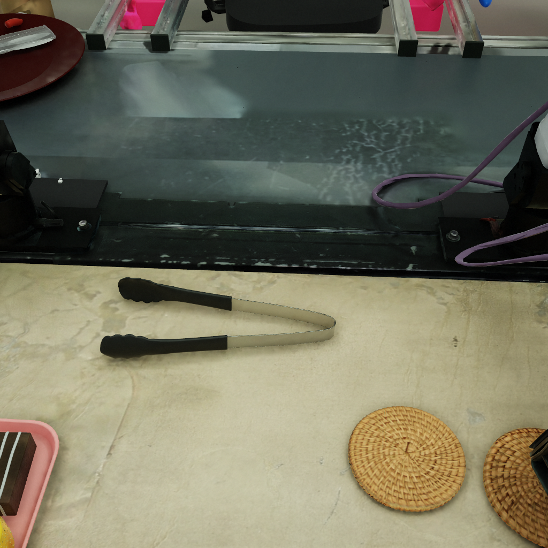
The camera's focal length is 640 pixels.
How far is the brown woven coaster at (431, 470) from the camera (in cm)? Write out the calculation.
Real span ≈ 10.2 cm
Edges: (348, 459), (465, 459)
Span in pixels = 465 - 348 = 117 px
Depth = focal length × real span / span in pixels = 640 × 10.2 / 117 = 55.8 cm
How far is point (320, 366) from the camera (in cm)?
63.4
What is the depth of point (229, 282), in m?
0.72
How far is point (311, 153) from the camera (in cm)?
88.4
